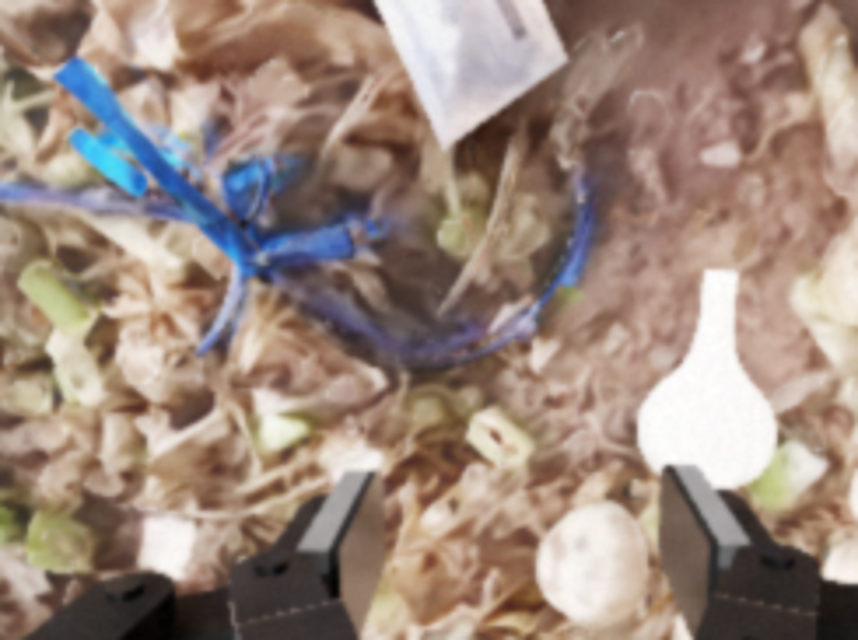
In this image, is the garlic bulb at x=604, y=564 narrower than 0.7 inches? -> no
How far away does the garlic bulb at x=604, y=564 sit from the point where this was shot? -> 10 inches
